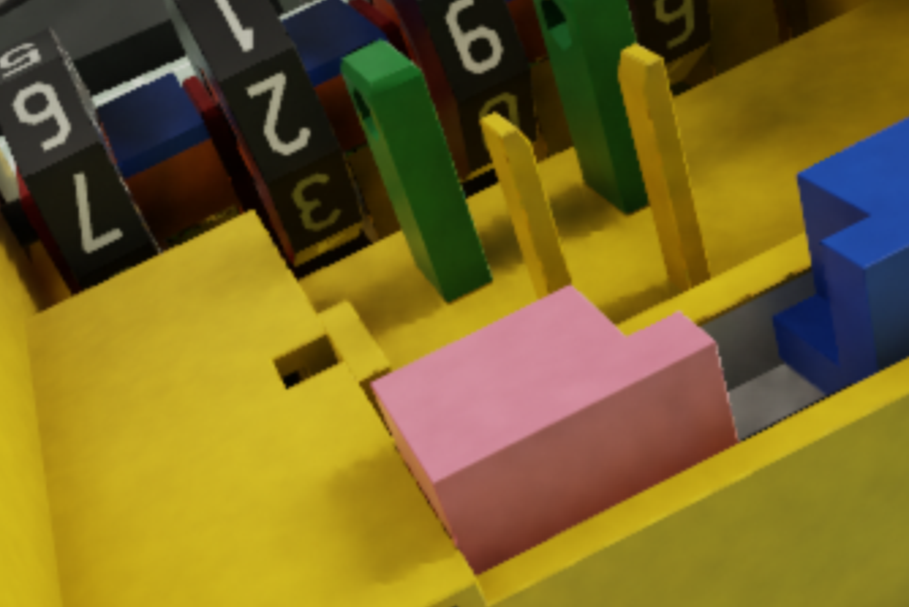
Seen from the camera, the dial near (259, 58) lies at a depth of 9 inches.
